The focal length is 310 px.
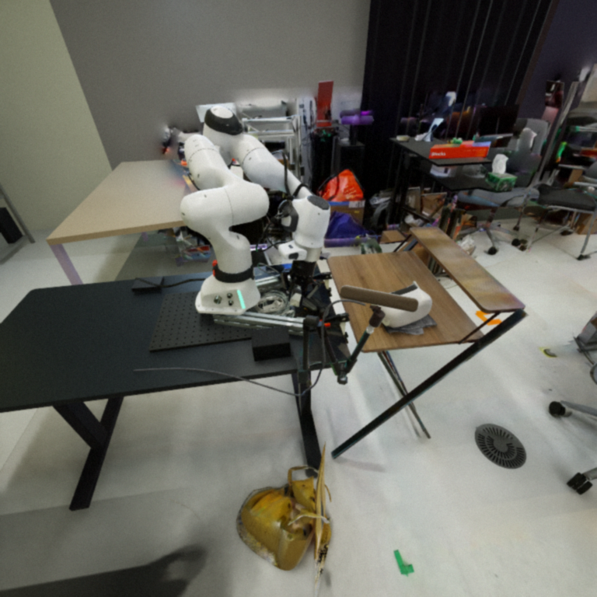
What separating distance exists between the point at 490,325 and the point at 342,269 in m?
1.378

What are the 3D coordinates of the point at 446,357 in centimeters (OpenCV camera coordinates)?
(92.2, 37.0, 191.7)

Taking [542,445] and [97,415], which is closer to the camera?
[542,445]

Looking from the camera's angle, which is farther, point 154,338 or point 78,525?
point 78,525

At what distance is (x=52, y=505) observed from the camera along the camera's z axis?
4.294ft

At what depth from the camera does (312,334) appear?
1.041 metres

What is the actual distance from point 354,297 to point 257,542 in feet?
3.613

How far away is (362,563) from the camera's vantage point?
1.141 meters

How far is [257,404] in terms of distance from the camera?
66.06 inches

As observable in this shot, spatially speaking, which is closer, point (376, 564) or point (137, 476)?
point (376, 564)

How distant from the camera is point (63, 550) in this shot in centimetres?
118.7

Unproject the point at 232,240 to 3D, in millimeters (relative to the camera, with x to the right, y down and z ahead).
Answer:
(-196, -171, 908)

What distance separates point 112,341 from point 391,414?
3.538 ft

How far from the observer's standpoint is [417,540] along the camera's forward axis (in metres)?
1.194

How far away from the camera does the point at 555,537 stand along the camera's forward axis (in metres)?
1.194

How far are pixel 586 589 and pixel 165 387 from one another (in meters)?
1.596

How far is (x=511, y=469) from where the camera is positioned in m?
1.392
